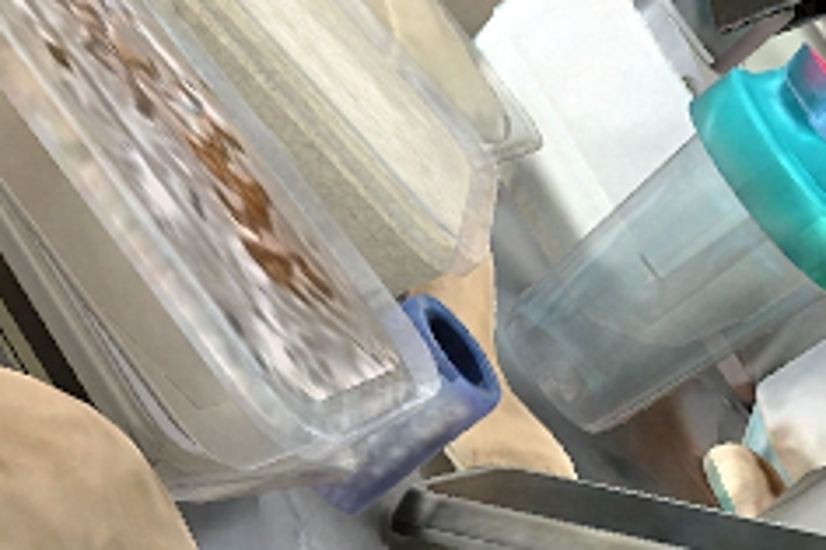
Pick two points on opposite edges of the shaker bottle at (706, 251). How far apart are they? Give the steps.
Actual size ≈ 7.5 cm
Edge pixels: (647, 177), (769, 329)
Apparent size = √((769 - 647)² + (329 - 177)²) = 195 px
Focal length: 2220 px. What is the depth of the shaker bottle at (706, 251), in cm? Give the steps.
Depth = focal length × actual size / apparent size = 2220 × 7.5 / 195 = 85.4 cm
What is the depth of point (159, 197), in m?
0.50
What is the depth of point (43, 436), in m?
0.44
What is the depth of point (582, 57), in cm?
98.3
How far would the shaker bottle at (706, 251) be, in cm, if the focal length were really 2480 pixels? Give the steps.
Depth = focal length × actual size / apparent size = 2480 × 7.5 / 195 = 95.4 cm
